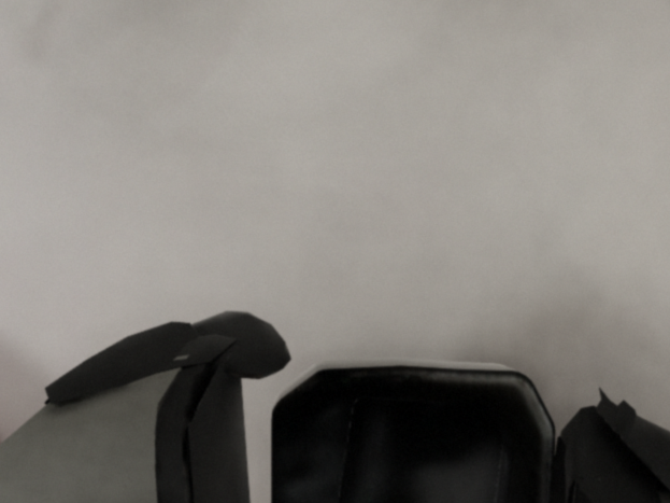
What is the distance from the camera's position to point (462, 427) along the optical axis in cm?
10.8

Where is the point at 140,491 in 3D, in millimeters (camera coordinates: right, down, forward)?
(-18, 22, 65)

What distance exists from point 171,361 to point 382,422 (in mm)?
42

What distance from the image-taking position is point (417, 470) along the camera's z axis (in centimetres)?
10.8

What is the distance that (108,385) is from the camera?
0.238 ft

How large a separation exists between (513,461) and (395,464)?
0.059 feet

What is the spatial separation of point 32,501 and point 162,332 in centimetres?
2.5

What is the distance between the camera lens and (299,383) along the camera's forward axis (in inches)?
4.14

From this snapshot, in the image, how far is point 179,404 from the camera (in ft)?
0.233

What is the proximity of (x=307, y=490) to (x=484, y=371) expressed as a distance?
1.25 inches

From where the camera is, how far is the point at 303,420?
0.103m

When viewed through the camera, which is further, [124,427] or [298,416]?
[298,416]

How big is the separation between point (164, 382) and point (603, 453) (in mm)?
61

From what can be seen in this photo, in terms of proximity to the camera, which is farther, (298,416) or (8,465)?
(298,416)

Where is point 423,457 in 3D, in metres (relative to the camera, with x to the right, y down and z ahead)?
(0.014, 0.032, 0.108)

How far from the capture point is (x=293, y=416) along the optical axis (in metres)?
0.103

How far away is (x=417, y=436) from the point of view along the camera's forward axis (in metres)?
0.108

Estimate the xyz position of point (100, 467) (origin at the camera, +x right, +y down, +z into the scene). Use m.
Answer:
(-0.022, 0.020, 0.065)

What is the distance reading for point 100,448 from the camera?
6.6cm

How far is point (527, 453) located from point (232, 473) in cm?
4.5

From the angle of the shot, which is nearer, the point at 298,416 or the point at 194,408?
the point at 194,408
